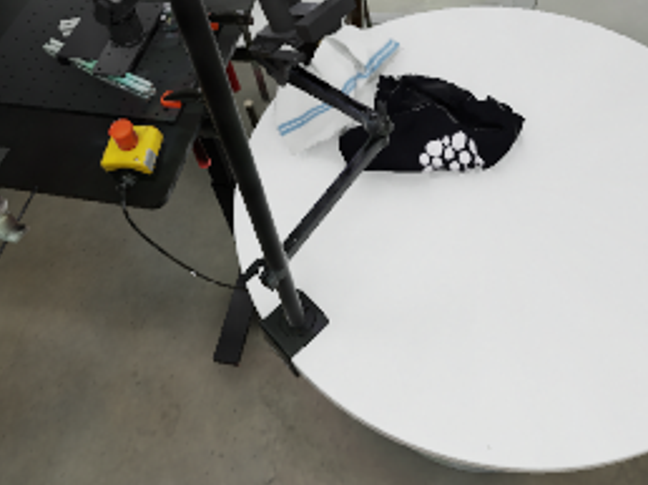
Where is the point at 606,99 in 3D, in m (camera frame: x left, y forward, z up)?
(-0.521, 1.216, 0.267)

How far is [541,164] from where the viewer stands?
45.82 inches

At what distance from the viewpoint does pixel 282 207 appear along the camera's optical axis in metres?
1.181

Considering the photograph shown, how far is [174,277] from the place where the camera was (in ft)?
6.390

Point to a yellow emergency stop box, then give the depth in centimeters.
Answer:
(154, 147), 107.8 centimeters

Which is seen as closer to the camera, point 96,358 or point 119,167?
point 119,167

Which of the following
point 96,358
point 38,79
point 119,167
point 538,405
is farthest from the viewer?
point 96,358

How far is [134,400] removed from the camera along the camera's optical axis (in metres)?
1.791

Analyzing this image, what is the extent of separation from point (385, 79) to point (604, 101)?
0.404m

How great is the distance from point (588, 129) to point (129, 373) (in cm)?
128.1

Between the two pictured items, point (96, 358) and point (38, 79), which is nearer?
point (38, 79)

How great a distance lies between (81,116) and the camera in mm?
1184

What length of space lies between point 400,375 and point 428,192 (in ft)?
1.034

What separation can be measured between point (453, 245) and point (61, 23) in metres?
0.867

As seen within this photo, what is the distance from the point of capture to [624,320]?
1.020 meters

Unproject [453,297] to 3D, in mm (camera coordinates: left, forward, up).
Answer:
(-196, 1066, -75)

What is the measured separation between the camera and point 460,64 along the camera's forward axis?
1299mm

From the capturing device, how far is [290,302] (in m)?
0.986
